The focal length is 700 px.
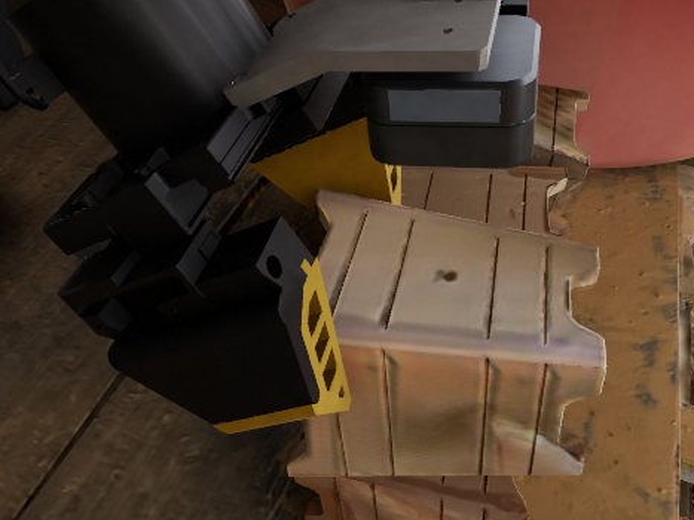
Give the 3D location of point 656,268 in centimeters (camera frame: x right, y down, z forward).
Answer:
(23.8, 0.6, 52.3)

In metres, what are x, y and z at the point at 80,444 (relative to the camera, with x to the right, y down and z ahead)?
(-0.151, 0.105, 0.409)

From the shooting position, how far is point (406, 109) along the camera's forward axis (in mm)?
163

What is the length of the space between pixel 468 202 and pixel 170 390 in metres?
0.210

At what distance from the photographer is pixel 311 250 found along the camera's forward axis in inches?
21.00

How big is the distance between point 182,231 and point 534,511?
28.6 cm

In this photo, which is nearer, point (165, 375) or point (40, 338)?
point (165, 375)

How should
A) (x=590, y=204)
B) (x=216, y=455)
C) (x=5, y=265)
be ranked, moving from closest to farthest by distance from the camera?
(x=216, y=455), (x=5, y=265), (x=590, y=204)

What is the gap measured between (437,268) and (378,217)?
0.034 metres

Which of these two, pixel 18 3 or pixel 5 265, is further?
pixel 18 3

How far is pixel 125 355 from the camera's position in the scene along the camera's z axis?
0.194 meters

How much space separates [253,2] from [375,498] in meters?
0.670

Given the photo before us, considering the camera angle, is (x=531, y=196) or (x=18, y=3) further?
(x=18, y=3)

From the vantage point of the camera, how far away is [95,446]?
16.09 inches

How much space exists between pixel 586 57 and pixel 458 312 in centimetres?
34.6

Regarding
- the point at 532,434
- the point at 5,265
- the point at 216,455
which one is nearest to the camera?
the point at 532,434

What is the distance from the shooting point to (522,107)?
6.22 inches

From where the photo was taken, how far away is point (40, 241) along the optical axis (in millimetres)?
536

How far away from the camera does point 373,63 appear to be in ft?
0.519

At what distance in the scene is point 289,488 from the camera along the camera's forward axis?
0.390 m

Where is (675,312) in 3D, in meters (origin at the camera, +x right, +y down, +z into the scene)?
(0.237, 0.038, 0.488)

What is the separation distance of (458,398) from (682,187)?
502 millimetres

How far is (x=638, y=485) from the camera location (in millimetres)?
389
